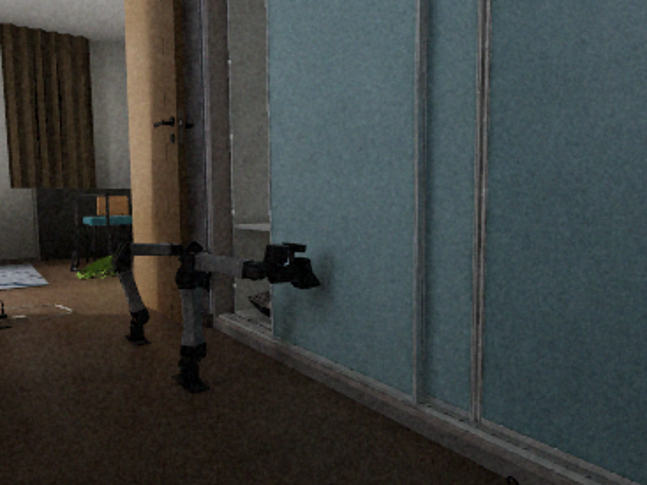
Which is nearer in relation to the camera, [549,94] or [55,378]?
[549,94]

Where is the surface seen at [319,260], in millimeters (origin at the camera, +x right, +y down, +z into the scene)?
(-12, 61, 1663)

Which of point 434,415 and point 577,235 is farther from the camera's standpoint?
point 434,415

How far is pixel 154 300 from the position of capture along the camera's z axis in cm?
277.6

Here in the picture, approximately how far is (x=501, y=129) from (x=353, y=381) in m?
0.870

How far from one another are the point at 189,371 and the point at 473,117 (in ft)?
3.947

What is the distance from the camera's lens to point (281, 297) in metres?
1.890

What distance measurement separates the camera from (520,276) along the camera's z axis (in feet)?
3.573

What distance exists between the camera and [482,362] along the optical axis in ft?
3.882

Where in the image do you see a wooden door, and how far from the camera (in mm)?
(163, 46), 2458 mm

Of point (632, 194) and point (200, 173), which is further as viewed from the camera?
point (200, 173)

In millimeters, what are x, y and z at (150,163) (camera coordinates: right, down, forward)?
(-955, -437, 2699)

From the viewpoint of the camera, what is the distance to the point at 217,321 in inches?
94.34

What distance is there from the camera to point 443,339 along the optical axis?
128.4 cm

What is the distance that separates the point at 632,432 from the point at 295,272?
0.967 m

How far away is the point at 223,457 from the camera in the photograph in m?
1.191

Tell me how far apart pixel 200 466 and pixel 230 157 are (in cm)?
158.3

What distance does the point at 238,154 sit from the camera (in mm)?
2415
